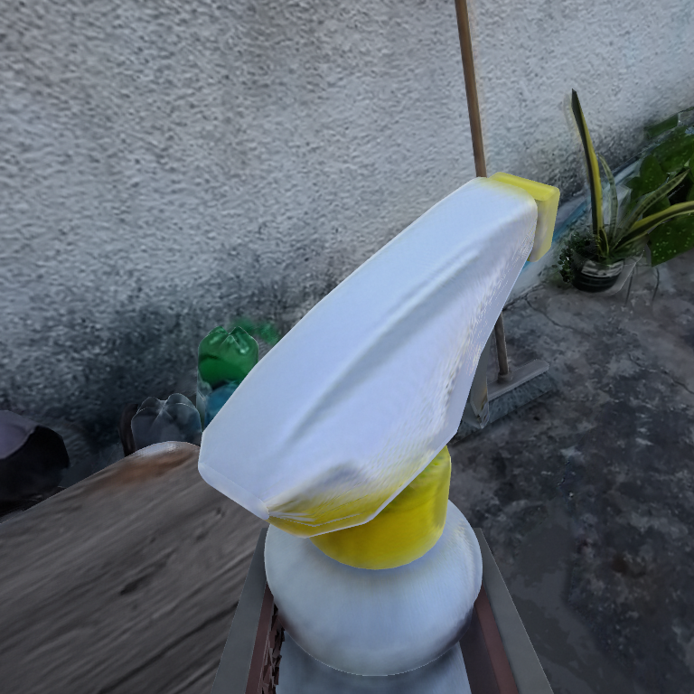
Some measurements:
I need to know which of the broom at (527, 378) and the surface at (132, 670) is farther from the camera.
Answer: the broom at (527, 378)
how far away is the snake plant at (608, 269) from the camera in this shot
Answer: roughly 166.5 centimetres
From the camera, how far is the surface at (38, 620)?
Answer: roughly 35.2 centimetres
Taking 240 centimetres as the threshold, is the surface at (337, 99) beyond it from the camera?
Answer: no
